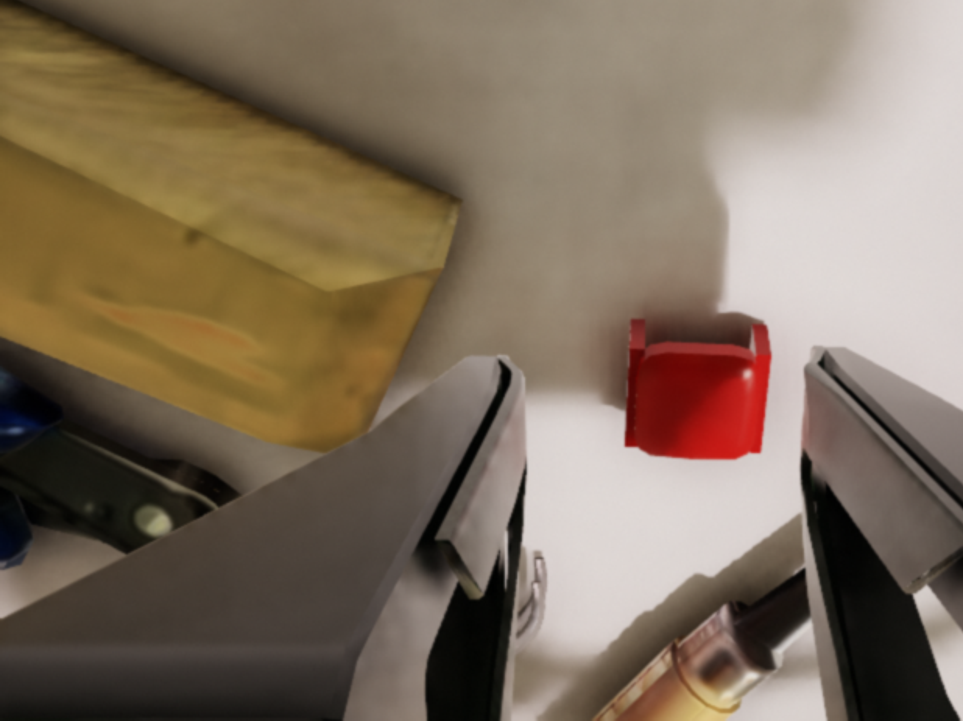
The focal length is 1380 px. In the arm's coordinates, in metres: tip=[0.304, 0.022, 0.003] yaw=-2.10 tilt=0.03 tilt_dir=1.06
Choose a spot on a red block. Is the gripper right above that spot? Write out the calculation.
Red block: at (705, 407)
Going straight down, the gripper lands at: (662, 297)
Offset right in the image ≈ 0.005 m
Offset up in the image ≈ -0.010 m
Image right, in the arm's axes = (cos(yaw), sin(yaw)) = (cos(-2.10), sin(-2.10)) = (-0.505, -0.863)
Image up, in the arm's axes = (-sin(yaw), cos(yaw)) = (0.863, -0.505)
Move = offset right × image right + offset up × image up = 0.005 × (-0.505, -0.863) + (-0.010) × (0.863, -0.505) = (-0.011, 0.001) m
New position = tip + move = (0.304, 0.022) + (-0.011, 0.001) = (0.293, 0.023) m
Length of the move = √((-0.011)² + 0.001²) = 0.011 m
Lined up (within 0.02 m)? 0.011 < 0.02, so yes
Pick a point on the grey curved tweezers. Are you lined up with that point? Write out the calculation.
Grey curved tweezers: at (527, 615)
Going straight down, the gripper lands at: (662, 297)
Offset right in the image ≈ -0.017 m
Offset up in the image ≈ -0.050 m
Image right, in the arm's axes = (cos(yaw), sin(yaw)) = (cos(-2.10), sin(-2.10)) = (-0.505, -0.863)
Image up, in the arm's axes = (-sin(yaw), cos(yaw)) = (0.863, -0.505)
Move = offset right × image right + offset up × image up = -0.017 × (-0.505, -0.863) + (-0.050) × (0.863, -0.505) = (-0.035, 0.040) m
New position = tip + move = (0.304, 0.022) + (-0.035, 0.040) = (0.269, 0.062) m
Length of the move = √((-0.035)² + 0.040²) = 0.053 m
Lined up (within 0.02 m)? 0.053 ≥ 0.02, so no
